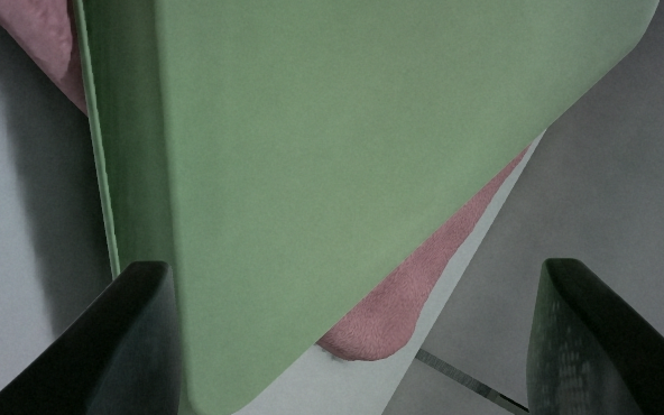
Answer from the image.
Judge whether the spot at [641, 371] lies more than 5 centimetres away from the camera. Return a boolean. true
Judge whether the spot at [128, 372] lies more than 13 centimetres away from the camera. Return a boolean. false
Judge whether the spot at [153, 143] lies more than 7.8 centimetres away from the camera. Return a boolean. true
Judge whether the spot at [555, 370] lies more than 23 centimetres away from the camera. Return a boolean. false
